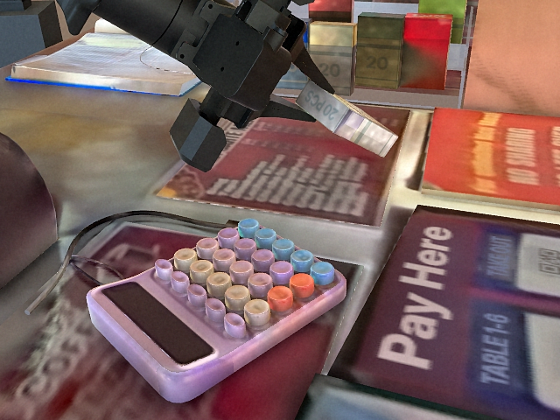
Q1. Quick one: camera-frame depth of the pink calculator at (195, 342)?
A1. 14 inches

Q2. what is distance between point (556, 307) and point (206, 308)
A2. 9 inches

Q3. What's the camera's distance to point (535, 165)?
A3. 23 inches

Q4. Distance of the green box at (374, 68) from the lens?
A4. 29 inches

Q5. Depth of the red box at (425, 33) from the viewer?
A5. 28 inches

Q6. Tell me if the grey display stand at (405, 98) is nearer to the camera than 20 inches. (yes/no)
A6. no

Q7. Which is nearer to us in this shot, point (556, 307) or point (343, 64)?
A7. point (556, 307)

